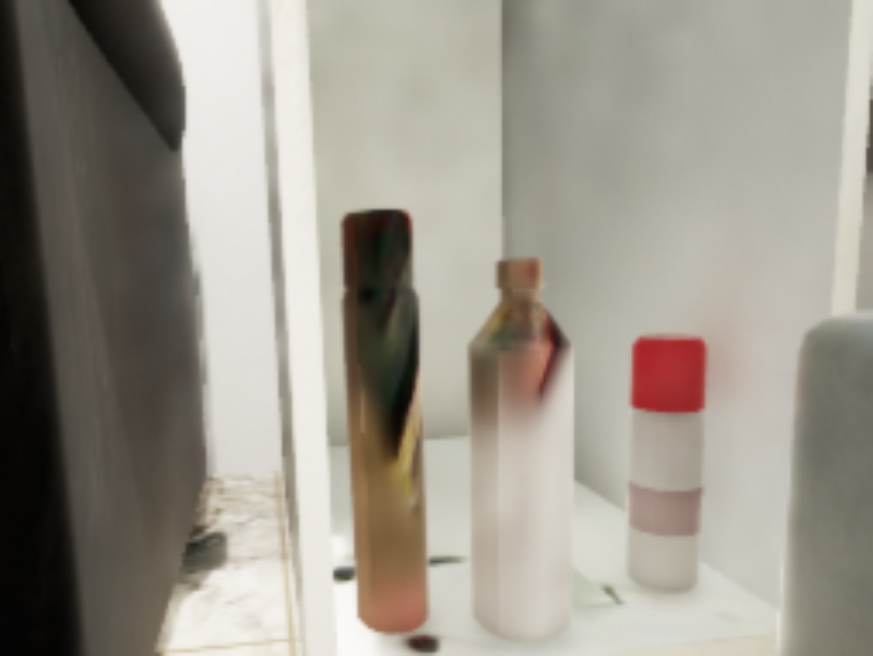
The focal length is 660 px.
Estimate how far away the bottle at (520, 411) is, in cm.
42.6
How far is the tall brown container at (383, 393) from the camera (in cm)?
43.8
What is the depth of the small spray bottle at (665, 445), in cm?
49.3
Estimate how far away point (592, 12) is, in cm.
66.7
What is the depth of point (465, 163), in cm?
93.3
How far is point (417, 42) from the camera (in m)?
0.901
